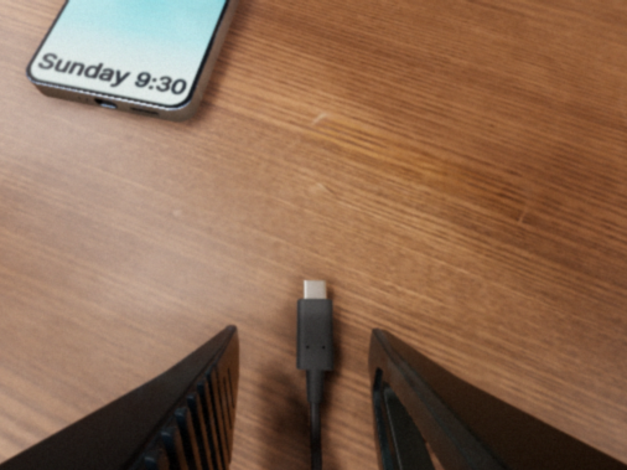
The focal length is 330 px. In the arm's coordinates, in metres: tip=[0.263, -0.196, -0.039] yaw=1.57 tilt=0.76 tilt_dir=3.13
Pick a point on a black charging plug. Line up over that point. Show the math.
Black charging plug: pixel (310, 335)
Going straight down, the gripper lands at: (302, 347)
Gap right in the picture ~ 0.002 m
Gap up in the picture ~ 0.003 m
Picture right, in the arm's axes = (cos(yaw), sin(yaw)) = (cos(1.57), sin(1.57)) = (0.001, 1.000)
Picture up, in the arm's axes = (-sin(yaw), cos(yaw)) = (-1.000, 0.001)
Move = gap right * picture right + gap up * picture up = 0.002 * (0.001, 1.000) + 0.003 * (-1.000, 0.001) = (-0.003, 0.002) m
Target = tip + move = (0.263, -0.196) + (-0.003, 0.002) = (0.260, -0.194) m
Length of the move = sqrt((-0.003)**2 + 0.002**2) = 0.004 m
Lined up to begin with (within 0.02 m)? 0.004 < 0.02, so yes
